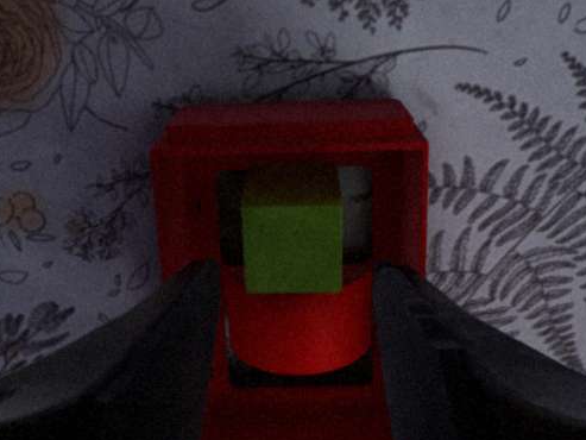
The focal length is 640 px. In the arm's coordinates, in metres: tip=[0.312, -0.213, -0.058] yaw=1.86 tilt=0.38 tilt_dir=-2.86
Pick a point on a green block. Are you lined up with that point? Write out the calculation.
Green block: pixel (295, 251)
Going straight down, the gripper lands at: (296, 219)
Gap right in the picture ≈ 0.000 m
Gap up in the picture ≈ -0.009 m
Picture right, in the arm's axes = (cos(yaw), sin(yaw)) = (cos(1.86), sin(1.86)) = (-0.285, 0.958)
Picture up, in the arm's axes = (-sin(yaw), cos(yaw)) = (-0.958, -0.285)
Move = gap right · picture right + gap up · picture up = 0.000 · (-0.285, 0.958) + (-0.009) · (-0.958, -0.285) = (0.009, 0.003) m
New position = tip + move = (0.312, -0.213) + (0.009, 0.003) = (0.321, -0.210) m
Distance to move = √(0.009² + 0.003²) = 0.009 m
Lined up (within 0.02 m)? 0.009 < 0.02, so yes
